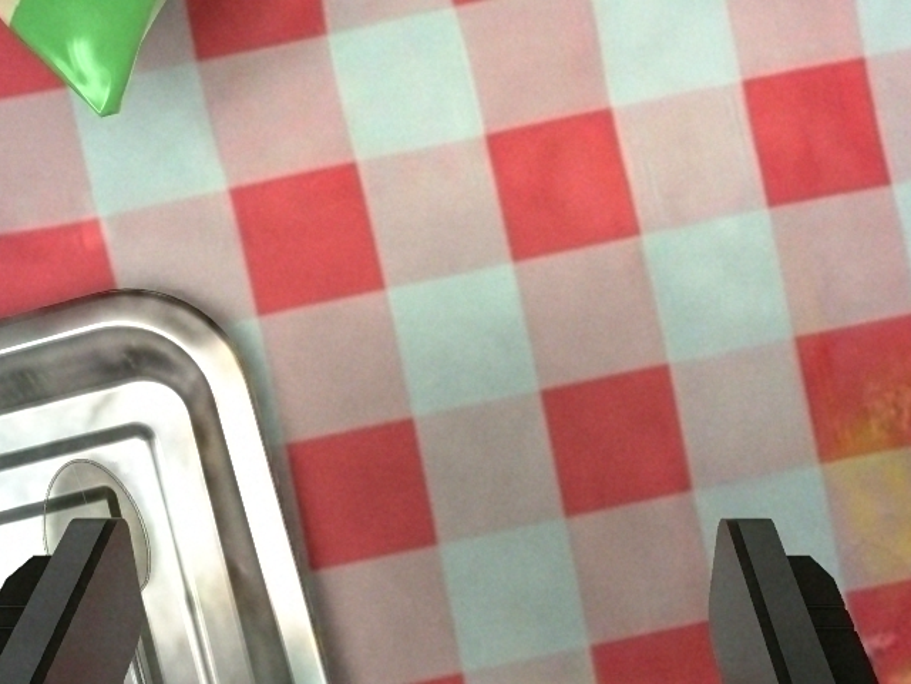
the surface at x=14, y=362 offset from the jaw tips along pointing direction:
15.3cm
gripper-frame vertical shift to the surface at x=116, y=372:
6.1cm down
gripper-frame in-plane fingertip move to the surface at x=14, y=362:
12.7cm left, 5.4cm down
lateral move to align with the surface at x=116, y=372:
10.1cm left
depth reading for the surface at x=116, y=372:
34.3cm
